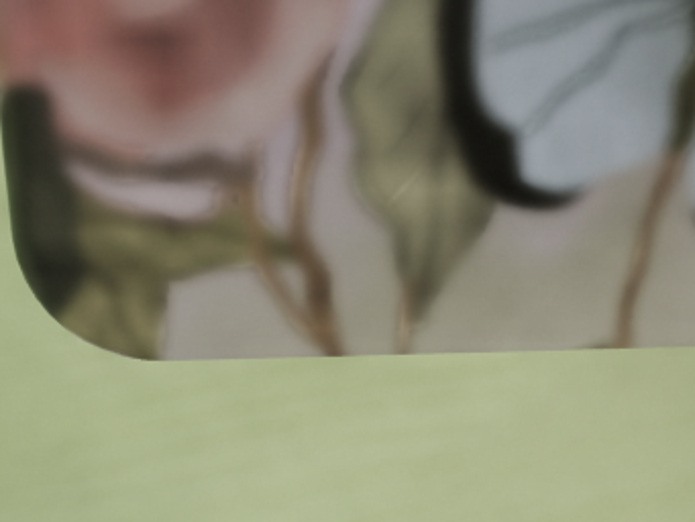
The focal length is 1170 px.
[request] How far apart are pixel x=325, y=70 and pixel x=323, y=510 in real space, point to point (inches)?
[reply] Close to 5.7 in.
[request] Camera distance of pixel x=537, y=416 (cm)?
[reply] It's about 23.0 cm away.
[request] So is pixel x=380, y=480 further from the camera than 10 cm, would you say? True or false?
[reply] true
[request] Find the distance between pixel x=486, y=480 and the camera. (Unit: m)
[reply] The depth is 0.235 m.
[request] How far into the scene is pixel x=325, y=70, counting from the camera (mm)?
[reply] 108 mm from the camera.
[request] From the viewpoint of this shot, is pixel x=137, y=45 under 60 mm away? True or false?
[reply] false
